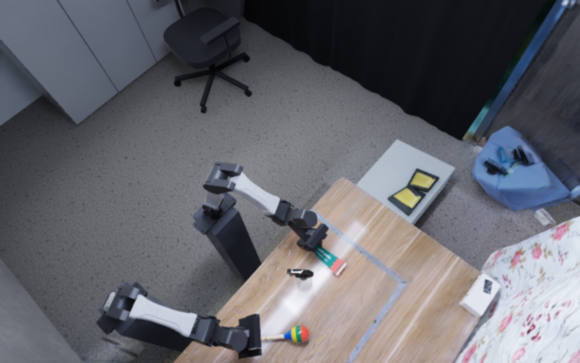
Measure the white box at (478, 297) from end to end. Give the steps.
Physical size ~ 14.4 cm
Edges: (469, 311), (491, 279)
Size in pixels = sqrt((491 - 469)**2 + (311 - 279)**2) = 39 px
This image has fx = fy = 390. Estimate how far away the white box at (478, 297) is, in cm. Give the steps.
Depth = focal length * physical size / size in pixels = 390 * 14.4 / 39 = 144.0 cm
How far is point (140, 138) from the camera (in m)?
2.95
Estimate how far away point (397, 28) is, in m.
2.41
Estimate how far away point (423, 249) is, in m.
1.54
